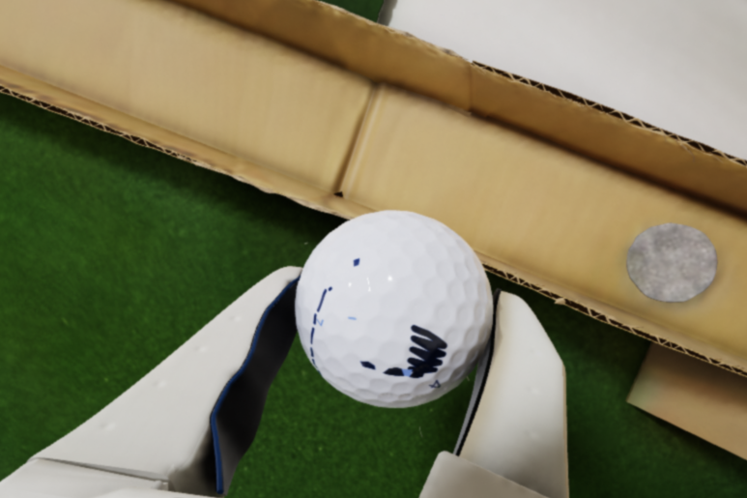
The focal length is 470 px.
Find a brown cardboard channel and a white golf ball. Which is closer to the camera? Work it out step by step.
Brown cardboard channel: pixel (209, 47), depth ≈ 19.2 cm
White golf ball: pixel (367, 332), depth ≈ 8.4 cm
Compare the depths: 8.4 < 19.2
Closer: white golf ball
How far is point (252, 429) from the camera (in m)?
0.083
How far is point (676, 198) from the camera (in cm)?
16.7
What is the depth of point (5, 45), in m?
0.195
